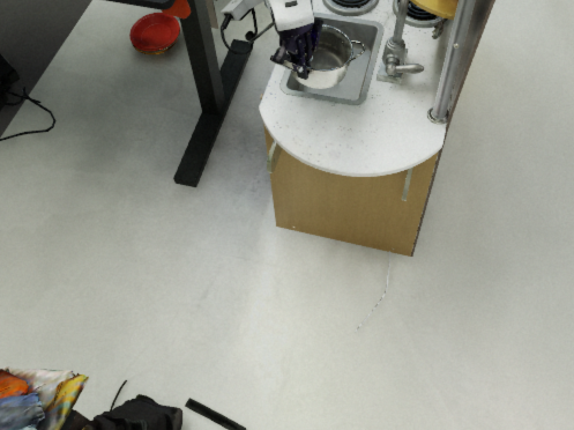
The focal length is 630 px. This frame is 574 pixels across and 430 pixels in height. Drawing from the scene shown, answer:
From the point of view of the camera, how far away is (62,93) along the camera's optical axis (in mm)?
2136

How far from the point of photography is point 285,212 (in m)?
1.743

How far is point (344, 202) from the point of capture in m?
1.619

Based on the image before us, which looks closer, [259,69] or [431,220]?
[431,220]

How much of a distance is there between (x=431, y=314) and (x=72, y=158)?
1.185m

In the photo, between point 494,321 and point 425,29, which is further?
point 494,321

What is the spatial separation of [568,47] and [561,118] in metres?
0.314

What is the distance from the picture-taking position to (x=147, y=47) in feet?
7.160

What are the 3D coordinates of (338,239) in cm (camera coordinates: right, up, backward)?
(14.7, -7.0, -179.3)

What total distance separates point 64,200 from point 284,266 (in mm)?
705

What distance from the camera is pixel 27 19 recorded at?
7.647 feet

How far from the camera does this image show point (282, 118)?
1.307 metres

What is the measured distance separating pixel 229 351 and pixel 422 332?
504mm

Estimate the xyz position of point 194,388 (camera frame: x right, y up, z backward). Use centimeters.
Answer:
(-23.3, -43.8, -160.1)

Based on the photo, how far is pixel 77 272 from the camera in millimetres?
1786

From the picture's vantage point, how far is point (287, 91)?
52.79 inches

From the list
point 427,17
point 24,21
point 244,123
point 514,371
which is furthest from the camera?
point 24,21
